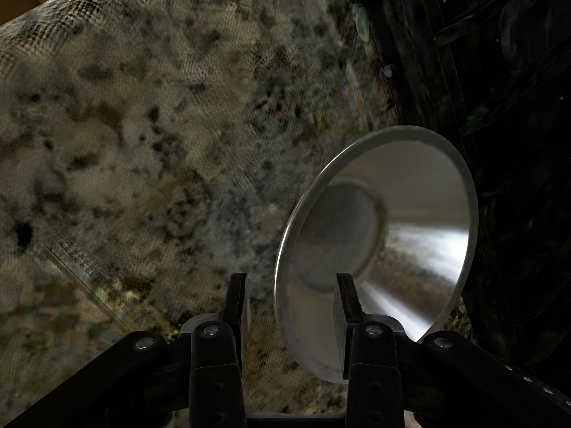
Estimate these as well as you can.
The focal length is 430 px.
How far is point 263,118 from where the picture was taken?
22.2 centimeters
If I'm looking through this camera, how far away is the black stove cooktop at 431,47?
23.8 centimeters
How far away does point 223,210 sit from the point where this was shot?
22.4 centimeters
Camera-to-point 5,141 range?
16.8 centimeters
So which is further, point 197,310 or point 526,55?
point 526,55
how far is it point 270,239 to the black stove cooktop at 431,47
13.8 centimeters
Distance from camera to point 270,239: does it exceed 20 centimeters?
yes
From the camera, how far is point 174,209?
21.0 centimeters
